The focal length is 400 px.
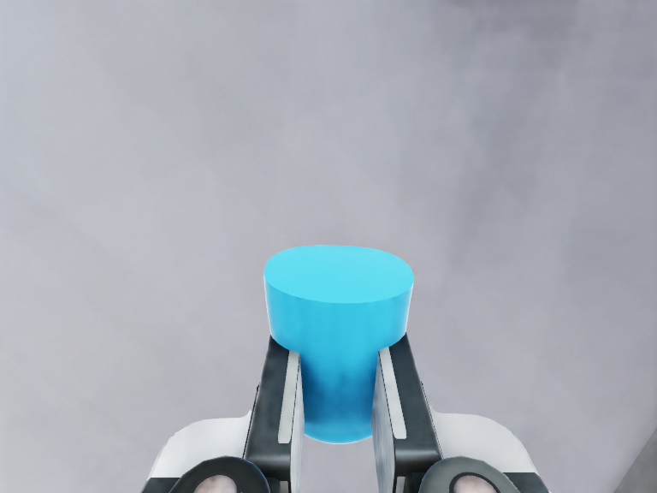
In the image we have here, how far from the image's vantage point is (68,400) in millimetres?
204

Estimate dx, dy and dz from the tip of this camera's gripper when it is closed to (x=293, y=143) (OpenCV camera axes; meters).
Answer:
(-0.015, -0.060, 0.059)

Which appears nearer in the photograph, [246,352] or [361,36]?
[361,36]

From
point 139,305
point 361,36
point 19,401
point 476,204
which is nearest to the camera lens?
point 361,36

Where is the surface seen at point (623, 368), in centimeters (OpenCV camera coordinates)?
(14.2, 5.9, 19.2)

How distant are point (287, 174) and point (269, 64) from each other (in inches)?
1.52

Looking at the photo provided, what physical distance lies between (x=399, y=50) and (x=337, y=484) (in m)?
0.226

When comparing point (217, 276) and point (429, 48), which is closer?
point (429, 48)

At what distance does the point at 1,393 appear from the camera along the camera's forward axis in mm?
202

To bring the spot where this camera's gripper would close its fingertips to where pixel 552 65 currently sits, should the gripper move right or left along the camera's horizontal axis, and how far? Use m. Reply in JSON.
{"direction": "right", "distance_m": 0.075}

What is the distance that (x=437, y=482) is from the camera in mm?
45

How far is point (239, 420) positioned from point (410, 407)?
2.6cm

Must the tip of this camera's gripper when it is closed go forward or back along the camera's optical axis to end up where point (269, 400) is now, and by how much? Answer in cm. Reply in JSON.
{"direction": "back", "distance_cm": 2.9}

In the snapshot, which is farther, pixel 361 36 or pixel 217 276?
pixel 217 276

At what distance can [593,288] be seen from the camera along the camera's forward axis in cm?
17.4

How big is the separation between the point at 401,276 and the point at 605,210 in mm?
132

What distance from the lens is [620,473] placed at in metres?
0.223

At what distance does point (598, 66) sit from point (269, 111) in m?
0.115

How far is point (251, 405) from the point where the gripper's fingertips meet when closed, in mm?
136

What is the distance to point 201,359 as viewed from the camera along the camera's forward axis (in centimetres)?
19.2

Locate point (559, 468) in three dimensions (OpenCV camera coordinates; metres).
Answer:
(0.129, 0.124, 0.222)

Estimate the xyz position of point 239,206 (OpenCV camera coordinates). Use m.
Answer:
(-0.036, -0.016, 0.159)

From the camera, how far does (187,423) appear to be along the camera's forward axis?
21.0cm

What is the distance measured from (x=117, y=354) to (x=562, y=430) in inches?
9.07

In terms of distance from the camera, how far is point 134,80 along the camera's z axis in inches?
5.51

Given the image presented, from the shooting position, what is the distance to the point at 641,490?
0.217 meters

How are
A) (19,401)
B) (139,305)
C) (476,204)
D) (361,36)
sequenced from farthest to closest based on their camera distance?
(19,401) > (139,305) > (476,204) > (361,36)
